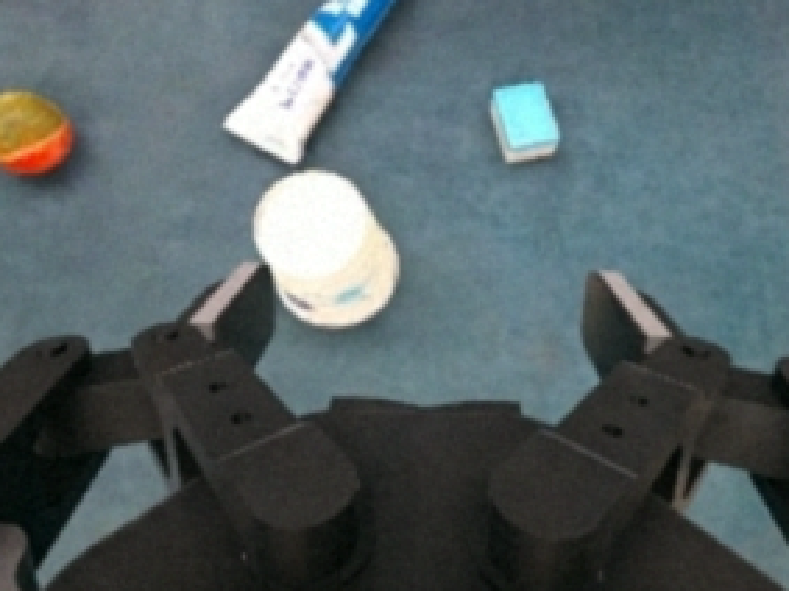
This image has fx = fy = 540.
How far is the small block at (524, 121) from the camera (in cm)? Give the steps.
Physical span ≈ 4.7 cm
Opposite edges: (513, 86), (535, 157)
Apparent span = sqrt((535 - 513)^2 + (157 - 86)^2) = 74 px
Distance = focal length * physical span / apparent span = 540 * 4.7 / 74 = 34.3 cm
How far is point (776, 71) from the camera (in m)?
0.369
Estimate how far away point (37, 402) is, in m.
0.084
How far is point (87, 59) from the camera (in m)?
0.382
